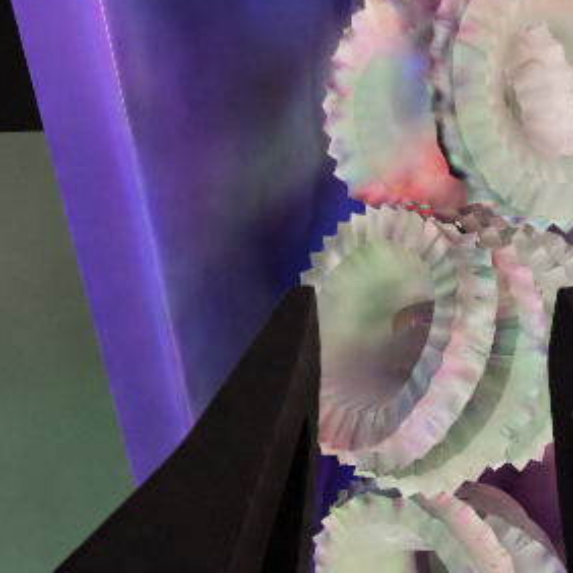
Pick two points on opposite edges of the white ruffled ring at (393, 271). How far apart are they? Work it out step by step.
Physical size ~ 5.7 cm
Edge pixels: (391, 207), (416, 457)
Size in the image = sqrt((416 - 391)**2 + (457 - 207)**2) = 251 px
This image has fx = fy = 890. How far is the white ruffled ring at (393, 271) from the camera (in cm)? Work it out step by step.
Depth = focal length * physical size / size in the image = 890 * 5.7 / 251 = 20.2 cm
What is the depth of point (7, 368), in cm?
97.9
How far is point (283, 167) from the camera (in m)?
0.225
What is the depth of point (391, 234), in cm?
20.7
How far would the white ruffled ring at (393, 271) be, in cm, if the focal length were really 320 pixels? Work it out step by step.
Depth = focal length * physical size / size in the image = 320 * 5.7 / 251 = 7.3 cm
